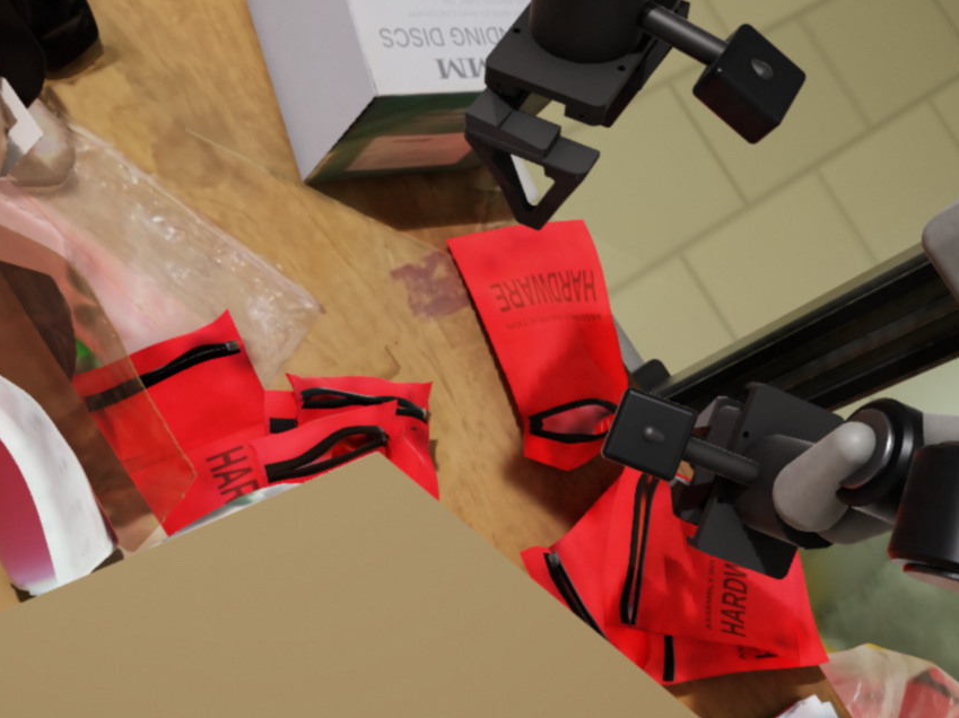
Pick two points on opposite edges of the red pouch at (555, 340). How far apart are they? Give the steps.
Actual span ~ 18.8 cm
Endpoints: (514, 225), (597, 454)
Span in the image = sqrt((597 - 514)**2 + (454 - 225)**2) = 244 px
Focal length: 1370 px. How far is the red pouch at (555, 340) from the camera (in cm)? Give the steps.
Depth = focal length * actual span / span in the image = 1370 * 18.8 / 244 = 105.6 cm
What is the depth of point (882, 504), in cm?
67.5
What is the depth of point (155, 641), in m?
0.39
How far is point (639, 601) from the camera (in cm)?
96.2
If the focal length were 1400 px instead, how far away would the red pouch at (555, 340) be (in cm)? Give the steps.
Depth = focal length * actual span / span in the image = 1400 * 18.8 / 244 = 107.9 cm
